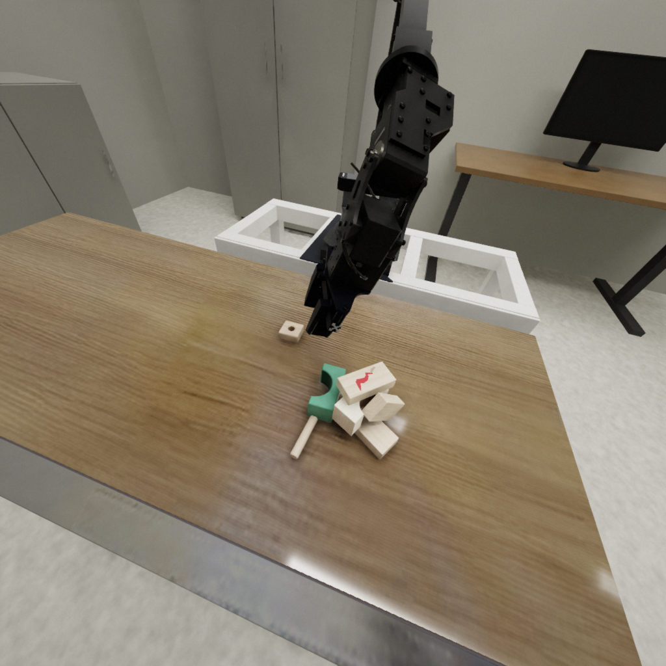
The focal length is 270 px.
I want to know how far the surface at [325, 353] is from the camera. Give it in centimeters. Just the number. 37.9
Would you say the green arch block at [319, 404] sits under 22 centimetres away from the camera? Reply YES or NO. NO
From the camera's point of view, which is nearer: the surface at [438, 301] or the surface at [324, 496]? surface at [324, 496]
distance camera the surface at [402, 423]
Give it in centimeters. Just the number. 31.5
What's the depth of the natural rectangle block at [378, 374] in this frame in centimeters? Just the number. 29.0
Quick one: how much further out is the surface at [467, 375] than the surface at [26, 473] in centimeters? Just the number. 13.3
Depth to the surface at [565, 589], please. Give it in centimeters. Just the number. 22.2
If I drew a straight line from the green arch block at [319, 404] to the surface at [438, 301], how long would it be in centimeters? Just the number. 32.7
